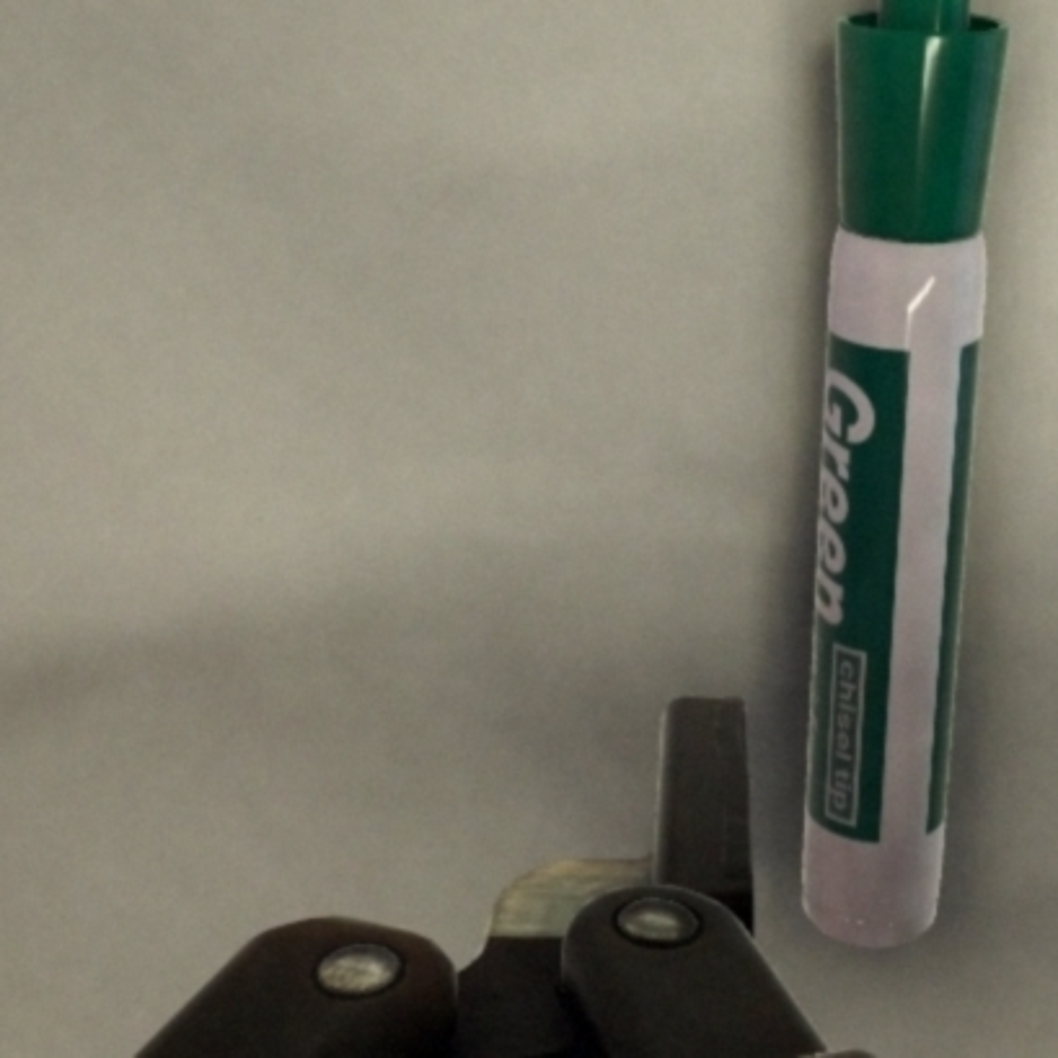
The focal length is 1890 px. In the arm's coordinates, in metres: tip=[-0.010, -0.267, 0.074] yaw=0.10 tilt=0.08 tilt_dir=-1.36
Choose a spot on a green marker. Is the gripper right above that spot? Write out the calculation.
Green marker: at (909, 614)
Spot straight below the gripper: (914, 546)
Error right in the image ≈ 0.000 m
Error up in the image ≈ -0.008 m
Image right, in the arm's axes = (cos(yaw), sin(yaw)) = (cos(0.10), sin(0.10)) = (0.995, 0.100)
Image up, in the arm's axes = (-sin(yaw), cos(yaw)) = (-0.100, 0.995)
Move = error right × image right + error up × image up = 0.000 × (0.995, 0.100) + (-0.008) × (-0.100, 0.995) = (0.001, -0.008) m
New position = tip + move = (-0.010, -0.267) + (0.001, -0.008) = (-0.009, -0.275) m
Length of the move = √(0.001² + (-0.008)²) = 0.008 m
Lined up (within 0.02 m)? 0.008 < 0.02, so yes
